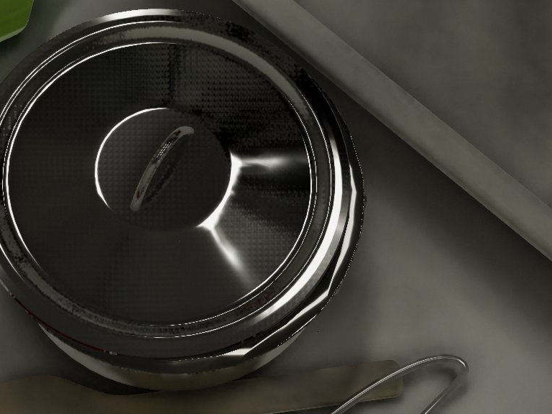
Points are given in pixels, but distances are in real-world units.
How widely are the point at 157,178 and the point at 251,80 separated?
40mm

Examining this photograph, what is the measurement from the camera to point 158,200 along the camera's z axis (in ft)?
1.035

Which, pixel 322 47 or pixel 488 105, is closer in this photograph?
pixel 322 47

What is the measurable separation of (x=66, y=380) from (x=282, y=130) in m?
0.090

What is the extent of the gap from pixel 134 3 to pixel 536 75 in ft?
0.417

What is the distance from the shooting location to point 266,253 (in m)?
0.317

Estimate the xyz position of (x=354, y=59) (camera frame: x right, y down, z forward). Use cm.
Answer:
(2.2, -4.2, 35.0)

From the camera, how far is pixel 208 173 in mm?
320

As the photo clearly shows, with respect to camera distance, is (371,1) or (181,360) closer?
(181,360)

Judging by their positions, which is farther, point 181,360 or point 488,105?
point 488,105

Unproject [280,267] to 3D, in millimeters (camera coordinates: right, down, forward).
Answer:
(1, 15, 317)

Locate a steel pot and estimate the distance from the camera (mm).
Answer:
[257,348], 308 mm

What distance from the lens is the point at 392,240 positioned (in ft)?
1.195

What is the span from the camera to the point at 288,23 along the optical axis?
1.155ft

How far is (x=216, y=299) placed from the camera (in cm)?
31.2

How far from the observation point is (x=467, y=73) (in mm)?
381

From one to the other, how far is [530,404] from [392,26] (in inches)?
4.85

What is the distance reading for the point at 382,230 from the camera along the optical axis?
365mm
